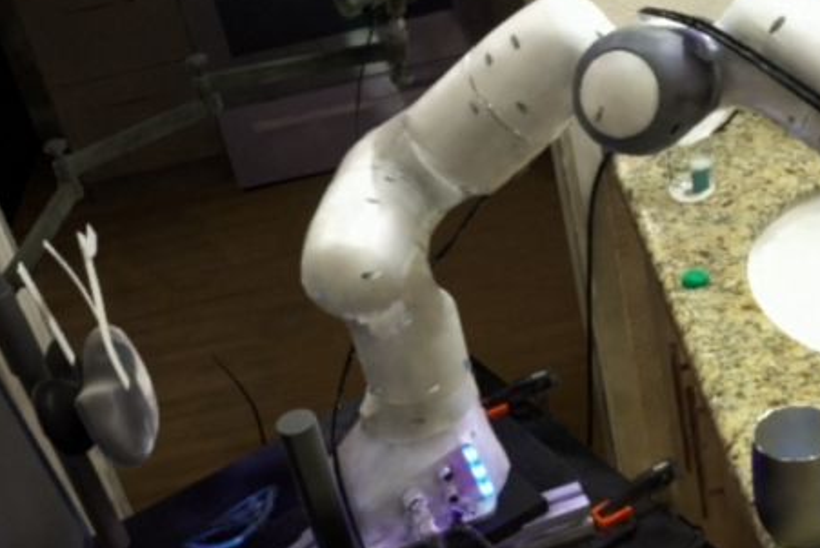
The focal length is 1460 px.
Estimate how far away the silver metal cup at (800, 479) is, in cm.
131.6
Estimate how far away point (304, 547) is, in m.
1.577
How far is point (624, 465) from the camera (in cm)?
244.6
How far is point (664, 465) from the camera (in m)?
1.583
